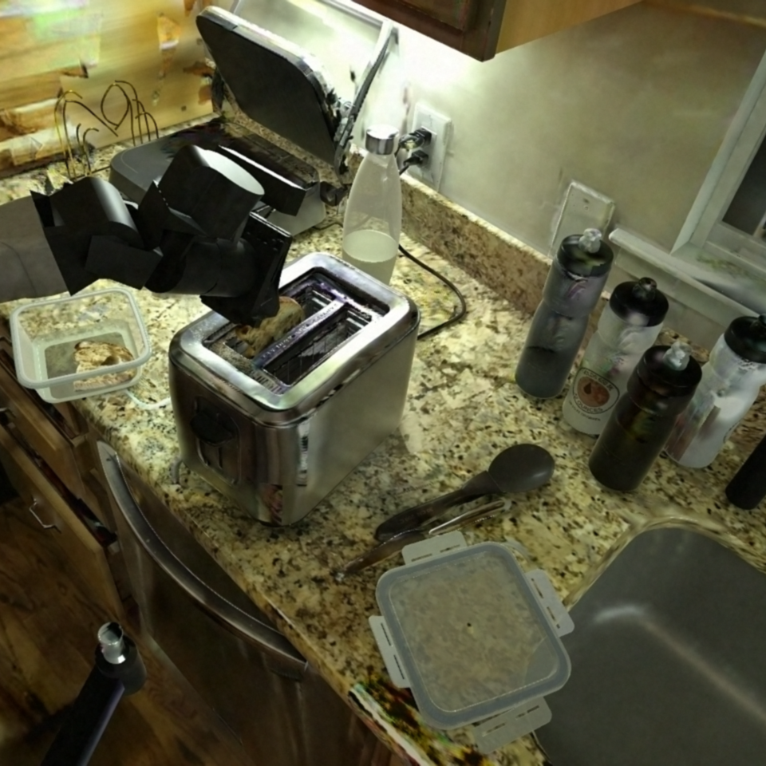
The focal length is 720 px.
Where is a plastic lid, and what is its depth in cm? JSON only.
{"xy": [452, 691], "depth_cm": 72.0}
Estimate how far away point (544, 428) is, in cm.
98.7
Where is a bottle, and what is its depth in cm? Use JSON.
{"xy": [373, 194], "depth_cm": 99.3}
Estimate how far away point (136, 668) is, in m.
0.45
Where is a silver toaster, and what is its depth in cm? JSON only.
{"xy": [238, 421], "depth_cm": 72.2}
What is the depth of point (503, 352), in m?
1.09
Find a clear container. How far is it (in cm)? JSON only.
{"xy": [37, 321], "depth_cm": 98.7}
